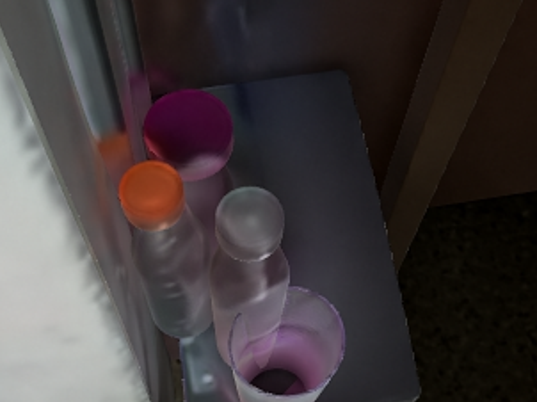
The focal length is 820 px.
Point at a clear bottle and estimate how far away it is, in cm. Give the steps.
Location: (237, 289)
Endpoints: (208, 277), (289, 277)
Span in pixels = 289 - 208 = 81 px
Actual span ≈ 4.7 cm
Distance = focal length * actual span / span in pixels = 820 * 4.7 / 81 = 47.6 cm
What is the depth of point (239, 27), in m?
0.64
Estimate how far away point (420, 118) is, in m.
0.66
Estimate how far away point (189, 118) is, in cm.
50.2
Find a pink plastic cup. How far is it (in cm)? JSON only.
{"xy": [297, 353], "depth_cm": 57.0}
